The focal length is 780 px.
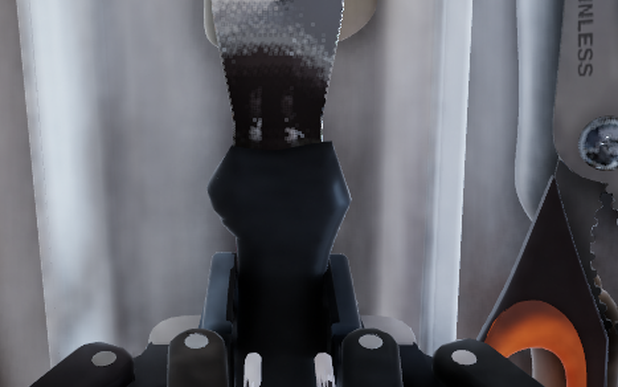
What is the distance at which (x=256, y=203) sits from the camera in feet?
0.600

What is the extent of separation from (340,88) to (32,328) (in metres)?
0.116

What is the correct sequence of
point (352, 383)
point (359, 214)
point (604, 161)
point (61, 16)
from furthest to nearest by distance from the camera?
point (359, 214) → point (604, 161) → point (61, 16) → point (352, 383)

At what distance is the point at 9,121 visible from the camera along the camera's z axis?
0.697ft

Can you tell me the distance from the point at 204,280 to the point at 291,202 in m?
0.060

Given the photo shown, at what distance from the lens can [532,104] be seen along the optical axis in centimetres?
21.8

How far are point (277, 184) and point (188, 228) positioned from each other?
5.2 cm

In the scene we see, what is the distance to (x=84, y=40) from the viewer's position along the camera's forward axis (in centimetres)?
19.4

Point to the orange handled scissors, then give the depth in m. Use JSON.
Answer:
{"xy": [597, 48], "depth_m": 0.203}

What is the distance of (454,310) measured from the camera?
19.5cm

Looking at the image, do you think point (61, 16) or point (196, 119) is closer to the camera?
point (61, 16)

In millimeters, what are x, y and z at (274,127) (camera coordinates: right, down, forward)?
(-8, -16, 184)

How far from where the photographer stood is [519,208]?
233mm

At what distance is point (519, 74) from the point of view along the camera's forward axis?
219 millimetres

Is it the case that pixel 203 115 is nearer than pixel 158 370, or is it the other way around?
pixel 158 370

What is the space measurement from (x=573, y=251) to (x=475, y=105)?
1.89 inches

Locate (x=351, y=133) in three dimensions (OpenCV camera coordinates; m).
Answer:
(0.012, -0.017, 0.222)

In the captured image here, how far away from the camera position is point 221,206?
184 millimetres
